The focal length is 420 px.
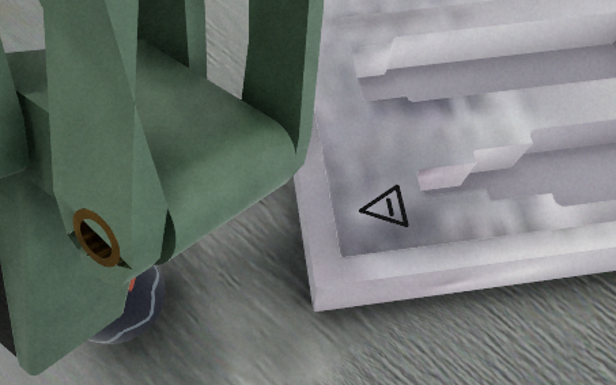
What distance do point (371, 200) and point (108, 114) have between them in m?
0.126

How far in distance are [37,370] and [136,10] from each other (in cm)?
7.8

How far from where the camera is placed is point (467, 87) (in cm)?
20.1

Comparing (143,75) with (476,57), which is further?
(476,57)

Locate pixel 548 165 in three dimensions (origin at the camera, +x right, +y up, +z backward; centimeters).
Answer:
(10.2, 1.1, -18.2)

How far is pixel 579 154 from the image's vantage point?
0.607 feet

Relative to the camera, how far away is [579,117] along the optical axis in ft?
0.556

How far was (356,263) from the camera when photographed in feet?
0.408

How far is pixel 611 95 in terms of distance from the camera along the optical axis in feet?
0.572

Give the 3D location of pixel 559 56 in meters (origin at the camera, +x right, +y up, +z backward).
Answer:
(0.119, 0.063, -0.209)

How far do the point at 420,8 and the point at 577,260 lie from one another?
123 millimetres

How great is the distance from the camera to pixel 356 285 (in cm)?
12.5

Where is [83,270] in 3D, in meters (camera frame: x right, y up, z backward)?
(-0.038, -0.013, -0.070)

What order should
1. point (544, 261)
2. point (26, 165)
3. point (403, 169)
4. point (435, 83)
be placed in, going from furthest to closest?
1. point (435, 83)
2. point (403, 169)
3. point (544, 261)
4. point (26, 165)

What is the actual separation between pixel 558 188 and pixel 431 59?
0.263 feet

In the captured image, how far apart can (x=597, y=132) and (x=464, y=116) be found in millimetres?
58

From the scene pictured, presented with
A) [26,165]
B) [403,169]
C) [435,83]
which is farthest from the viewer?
[435,83]

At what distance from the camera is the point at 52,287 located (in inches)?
2.59

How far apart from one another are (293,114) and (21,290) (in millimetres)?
49

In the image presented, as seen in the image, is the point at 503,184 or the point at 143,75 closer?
the point at 143,75

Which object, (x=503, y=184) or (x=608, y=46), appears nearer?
(x=503, y=184)

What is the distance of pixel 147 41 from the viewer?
65 millimetres

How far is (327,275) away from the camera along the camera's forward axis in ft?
0.402
